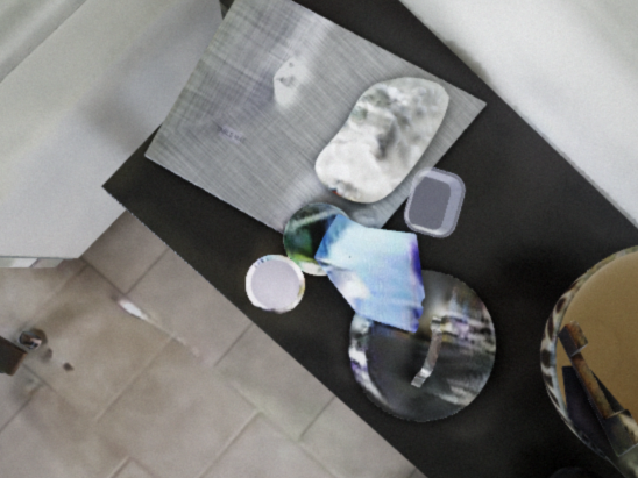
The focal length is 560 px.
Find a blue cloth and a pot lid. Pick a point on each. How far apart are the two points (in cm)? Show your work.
Blue cloth: at (384, 290), depth ≈ 80.9 cm
Pot lid: at (459, 369), depth ≈ 81.4 cm
Difference across the image ≈ 15.8 cm
Depth difference = 81.4 − 80.9 = 0.5 cm
Distance = √(difference across the image² + depth difference²) = √(15.8² + 0.5²) = 15.8 cm
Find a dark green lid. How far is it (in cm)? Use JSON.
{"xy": [304, 240], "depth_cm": 80.8}
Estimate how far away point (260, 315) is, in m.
0.817
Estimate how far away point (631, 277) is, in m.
0.782
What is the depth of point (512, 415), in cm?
84.7
